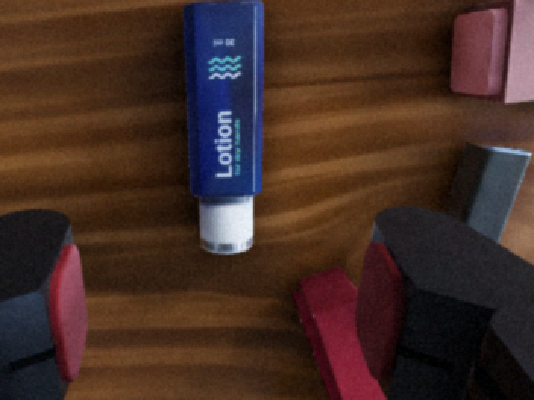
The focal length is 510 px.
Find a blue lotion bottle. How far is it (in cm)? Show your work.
Location: (228, 146)
Edge pixels: (223, 0), (223, 196)
Span in the image = 196 − 0 = 196 px
Physical span ≈ 6.6 cm
Depth = focal length × physical span ÷ span in the image = 510 × 6.6 ÷ 196 = 17.2 cm
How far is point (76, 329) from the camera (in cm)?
14.3
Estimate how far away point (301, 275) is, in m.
0.221
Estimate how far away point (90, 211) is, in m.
0.212
